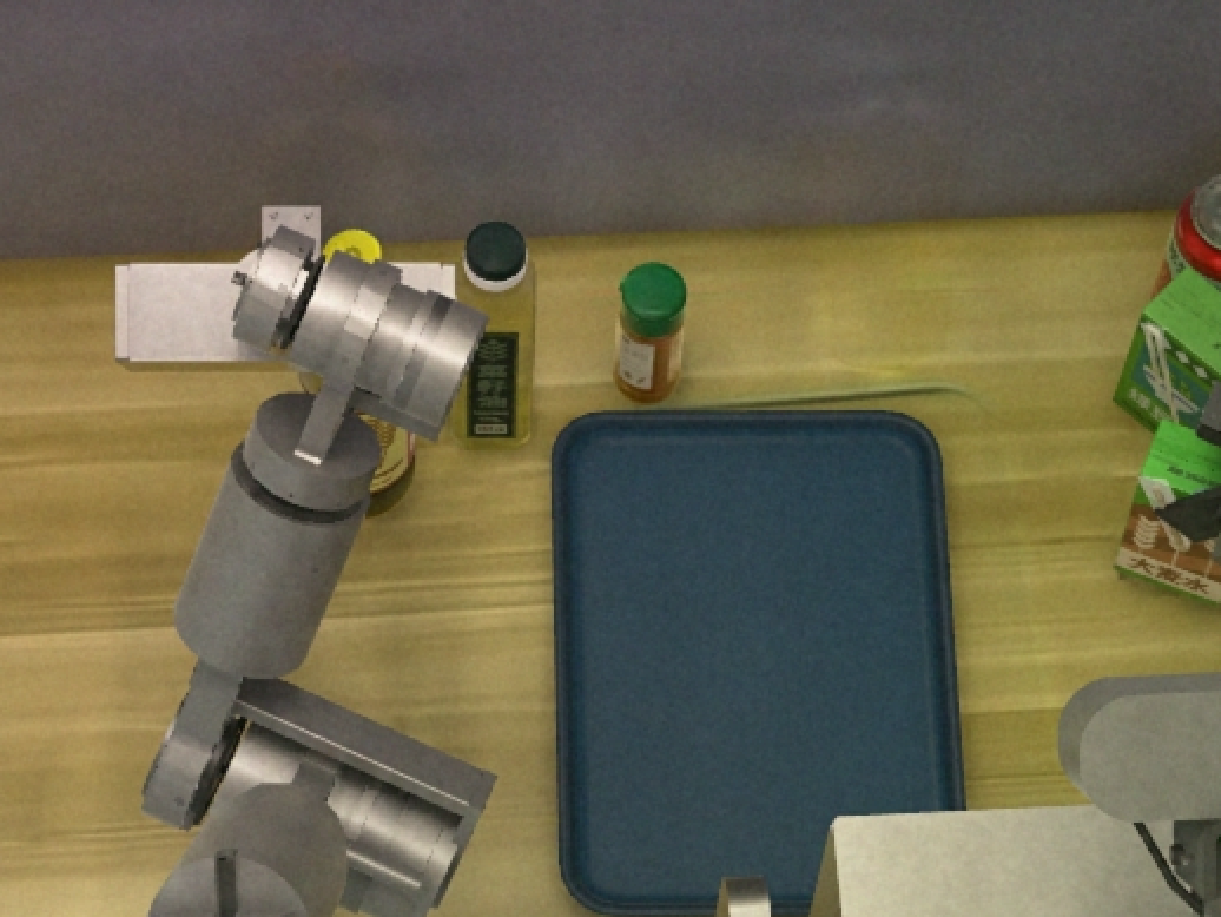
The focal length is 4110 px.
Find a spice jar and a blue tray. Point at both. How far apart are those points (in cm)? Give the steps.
Spice jar: pixel (656, 378), depth ≈ 226.3 cm
Blue tray: pixel (710, 649), depth ≈ 222.2 cm
Difference in the image plane ≈ 15.0 cm
Depth difference = 226.3 − 222.2 = 4.1 cm
Straight-line distance = √(difference in the image plane² + depth difference²) = √(15.0² + 4.1²) = 15.6 cm
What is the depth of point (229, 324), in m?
1.831
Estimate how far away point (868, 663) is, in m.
2.220
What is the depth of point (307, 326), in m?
1.676
